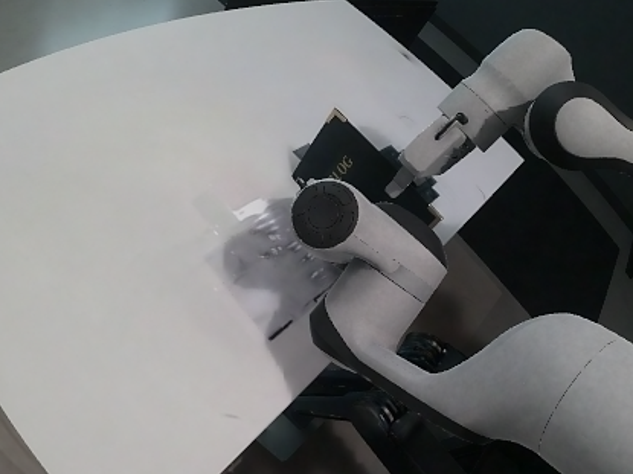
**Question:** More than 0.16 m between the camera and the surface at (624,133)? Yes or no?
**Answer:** yes

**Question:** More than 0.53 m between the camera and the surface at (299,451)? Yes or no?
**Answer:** yes

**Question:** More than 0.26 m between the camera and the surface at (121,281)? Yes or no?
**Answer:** yes

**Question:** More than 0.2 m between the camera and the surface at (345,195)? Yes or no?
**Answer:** yes

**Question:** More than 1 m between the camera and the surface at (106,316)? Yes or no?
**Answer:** no

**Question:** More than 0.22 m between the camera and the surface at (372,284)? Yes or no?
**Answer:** yes

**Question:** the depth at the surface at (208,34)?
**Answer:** It's 0.921 m away.

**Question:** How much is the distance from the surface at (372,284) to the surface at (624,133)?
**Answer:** My estimate is 0.321 m.

